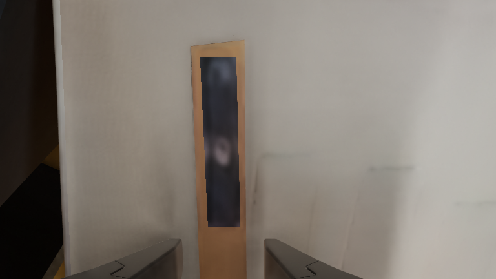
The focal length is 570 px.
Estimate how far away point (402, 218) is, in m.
0.18
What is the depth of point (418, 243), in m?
0.19
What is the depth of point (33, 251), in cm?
76.9
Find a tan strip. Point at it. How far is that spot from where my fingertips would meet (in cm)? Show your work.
Where the fingertips would meet: at (223, 249), depth ≈ 17.7 cm
Tan strip: at (213, 125), depth ≈ 17.2 cm
Forward = object depth - fingertip depth = 17.2 - 17.7 = -0.5 cm
Right of the fingertips ≈ -0.3 cm
Down from the fingertips ≈ -3.9 cm
Straight-line distance = √(forward² + right² + down²) = √((-0.5)² + (-0.3)² + (-3.9)²) = 3.9 cm
